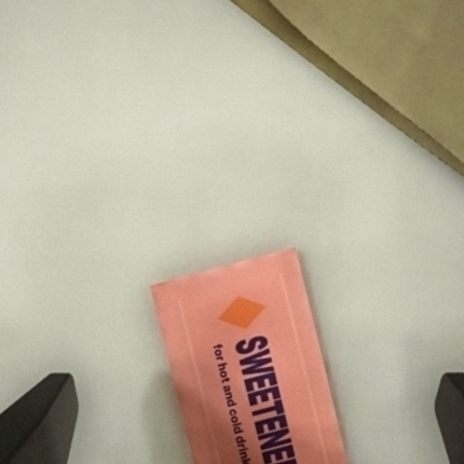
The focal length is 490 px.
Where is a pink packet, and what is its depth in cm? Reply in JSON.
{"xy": [283, 455], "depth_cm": 11.5}
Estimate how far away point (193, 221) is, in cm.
12.1
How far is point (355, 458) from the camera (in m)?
0.12
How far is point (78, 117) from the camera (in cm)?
12.3
